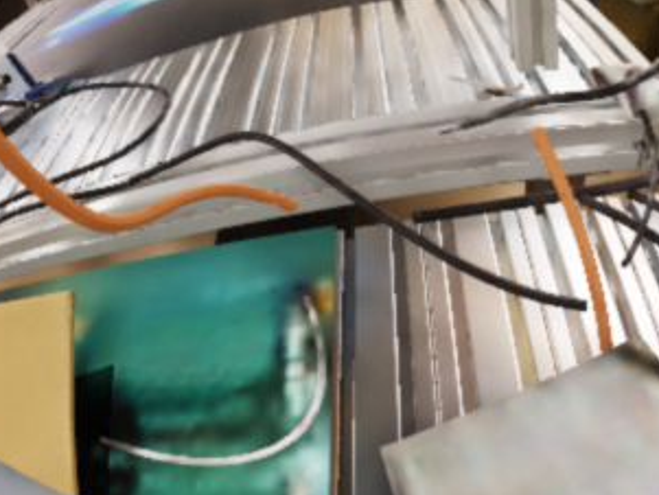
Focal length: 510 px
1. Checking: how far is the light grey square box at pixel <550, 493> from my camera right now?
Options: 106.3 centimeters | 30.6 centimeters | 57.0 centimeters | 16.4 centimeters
16.4 centimeters
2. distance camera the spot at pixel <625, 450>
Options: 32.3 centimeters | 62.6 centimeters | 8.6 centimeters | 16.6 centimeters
16.6 centimeters
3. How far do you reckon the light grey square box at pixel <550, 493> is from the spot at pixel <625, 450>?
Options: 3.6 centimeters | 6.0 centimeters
3.6 centimeters
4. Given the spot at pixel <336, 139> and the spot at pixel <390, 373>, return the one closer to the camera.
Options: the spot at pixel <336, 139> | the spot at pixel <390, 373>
the spot at pixel <390, 373>
